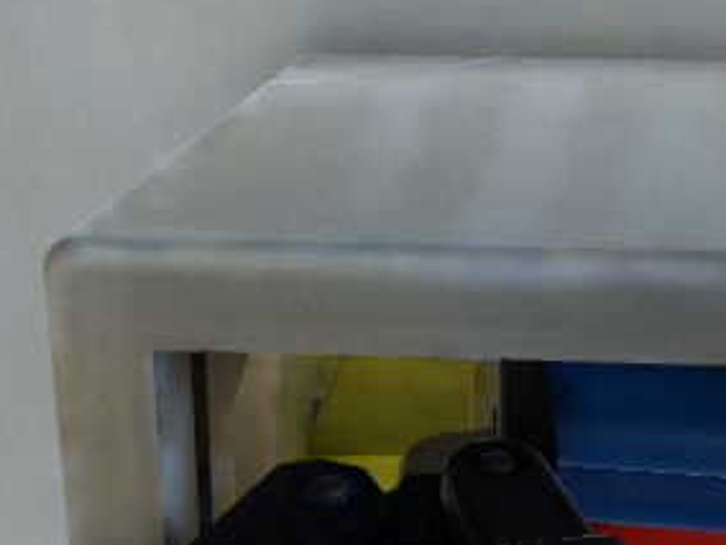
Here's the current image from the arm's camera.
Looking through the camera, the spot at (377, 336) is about 10.2 cm away.
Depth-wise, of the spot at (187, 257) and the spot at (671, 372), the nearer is the spot at (187, 257).
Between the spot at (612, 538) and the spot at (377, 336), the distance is 2.8 cm.
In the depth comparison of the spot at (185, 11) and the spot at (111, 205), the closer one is the spot at (111, 205).
